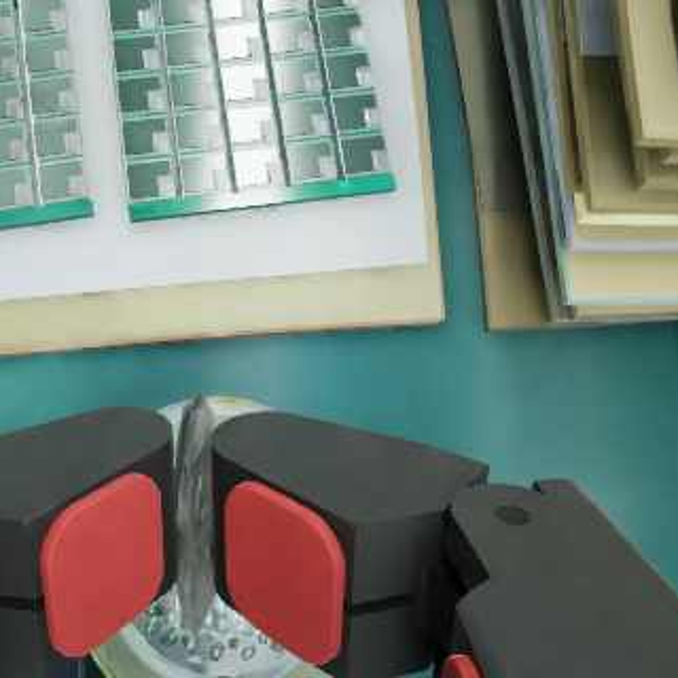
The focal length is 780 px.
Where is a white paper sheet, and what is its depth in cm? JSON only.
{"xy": [147, 246], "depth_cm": 29.9}
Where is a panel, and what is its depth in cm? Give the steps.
Location: (363, 174)
Edge pixels: (117, 112), (372, 83)
Apparent span = √((372 - 117)² + (112 - 83)²) = 257 px
Actual span ≈ 10.2 cm
Distance = focal length · actual span / apparent span = 780 · 10.2 / 257 = 31.0 cm
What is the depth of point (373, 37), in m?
0.320
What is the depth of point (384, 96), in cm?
31.4
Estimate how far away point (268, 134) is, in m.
0.305
